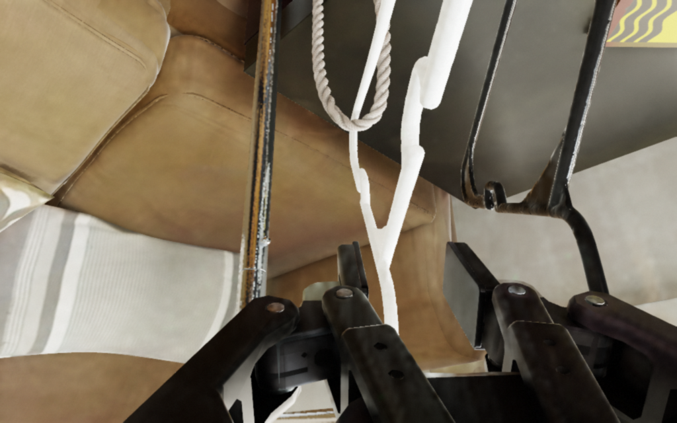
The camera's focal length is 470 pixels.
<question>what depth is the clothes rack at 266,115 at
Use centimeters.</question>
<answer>45.8 cm</answer>
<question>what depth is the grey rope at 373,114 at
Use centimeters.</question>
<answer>40.5 cm</answer>
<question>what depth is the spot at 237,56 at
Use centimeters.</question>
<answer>75.3 cm</answer>
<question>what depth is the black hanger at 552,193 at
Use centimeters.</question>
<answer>21.6 cm</answer>
